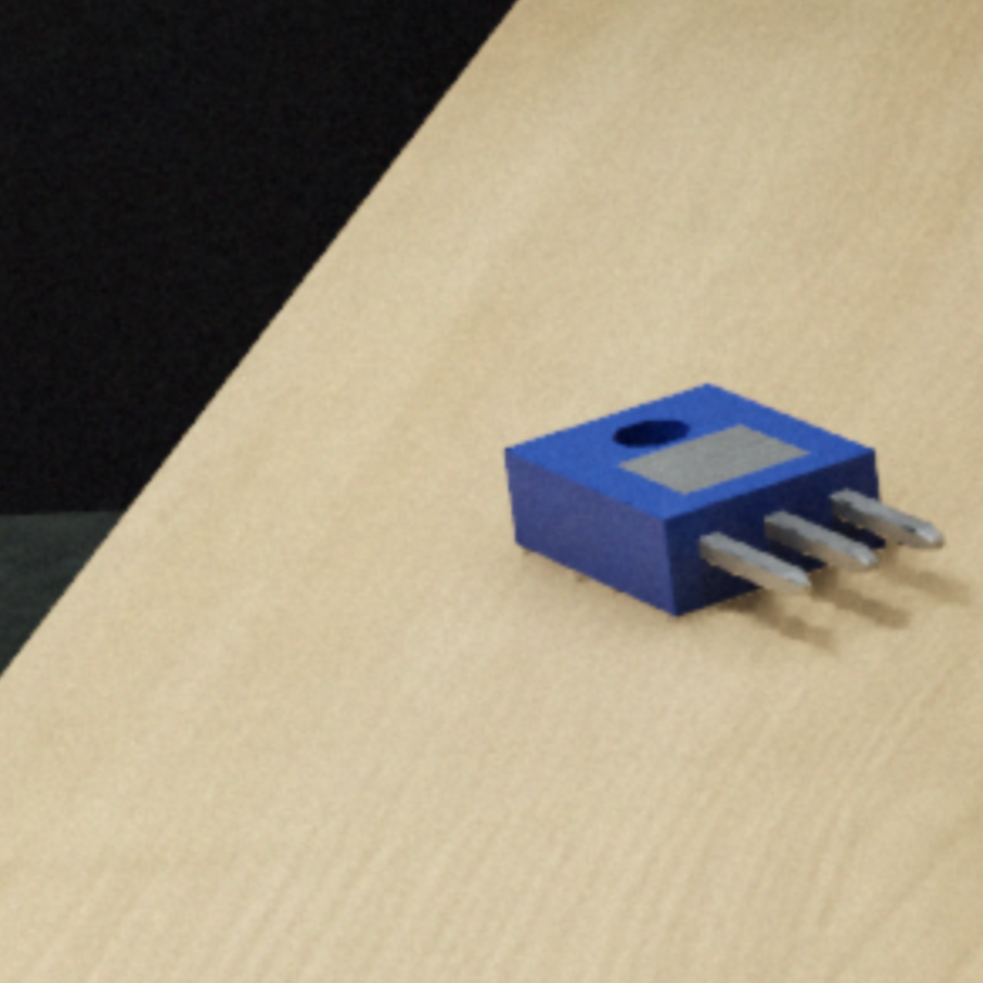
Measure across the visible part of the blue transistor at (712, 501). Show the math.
Actual size ≈ 3.8 cm
Edge pixels: (542, 555), (875, 451)
Size in pixels = sqrt((875 - 542)^2 + (555 - 451)^2) = 349 px
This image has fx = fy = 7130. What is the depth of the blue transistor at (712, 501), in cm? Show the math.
Depth = focal length * actual size / size in pixels = 7130 * 3.8 / 349 = 77.6 cm
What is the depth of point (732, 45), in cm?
91.7
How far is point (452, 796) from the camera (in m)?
0.69
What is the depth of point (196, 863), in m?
0.68
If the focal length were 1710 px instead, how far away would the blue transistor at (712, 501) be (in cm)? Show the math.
Depth = focal length * actual size / size in pixels = 1710 * 3.8 / 349 = 18.6 cm
